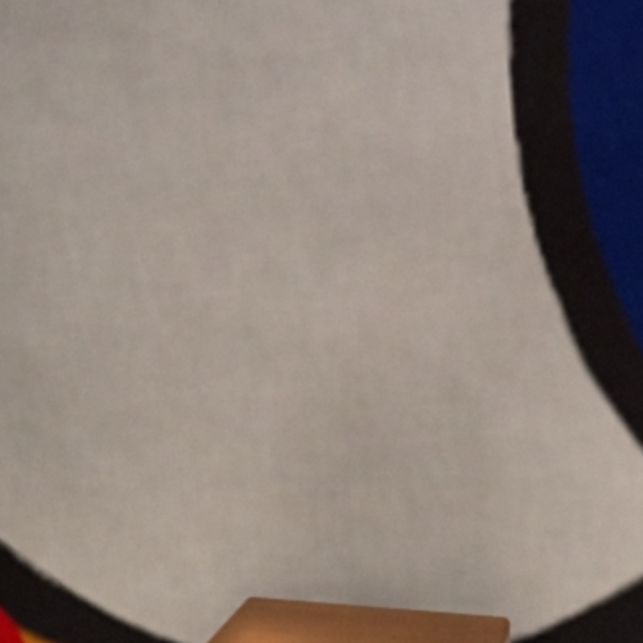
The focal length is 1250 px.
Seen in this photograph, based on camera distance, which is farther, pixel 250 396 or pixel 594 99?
pixel 250 396

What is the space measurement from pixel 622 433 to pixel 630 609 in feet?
0.116

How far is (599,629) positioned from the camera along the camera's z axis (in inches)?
9.78

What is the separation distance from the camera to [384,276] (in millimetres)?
250

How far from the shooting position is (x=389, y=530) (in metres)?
0.256

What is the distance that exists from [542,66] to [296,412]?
0.083 meters

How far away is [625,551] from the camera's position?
0.246m

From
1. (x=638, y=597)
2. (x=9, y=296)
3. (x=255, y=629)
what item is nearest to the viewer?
(x=255, y=629)

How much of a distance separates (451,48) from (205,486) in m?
0.102

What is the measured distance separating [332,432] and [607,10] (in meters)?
0.097

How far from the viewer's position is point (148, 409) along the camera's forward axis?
0.262 m

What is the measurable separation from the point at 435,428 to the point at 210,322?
0.051 meters

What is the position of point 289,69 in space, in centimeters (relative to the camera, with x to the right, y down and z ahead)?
(-0.6, -4.9, 24.8)

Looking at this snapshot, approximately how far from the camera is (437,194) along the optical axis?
245mm

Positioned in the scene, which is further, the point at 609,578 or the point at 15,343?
the point at 15,343

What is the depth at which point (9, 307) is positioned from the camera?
0.267 m

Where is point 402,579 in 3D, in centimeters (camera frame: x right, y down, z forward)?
(1.7, 5.3, 25.6)

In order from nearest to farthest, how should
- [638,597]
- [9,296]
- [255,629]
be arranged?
1. [255,629]
2. [638,597]
3. [9,296]

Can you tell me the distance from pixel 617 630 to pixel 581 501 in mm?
27

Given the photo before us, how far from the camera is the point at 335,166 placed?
249mm

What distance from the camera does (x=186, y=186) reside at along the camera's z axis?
0.838ft

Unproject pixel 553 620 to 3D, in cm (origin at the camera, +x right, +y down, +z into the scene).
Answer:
(4.7, 6.0, 25.0)

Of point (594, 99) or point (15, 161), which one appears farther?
point (15, 161)
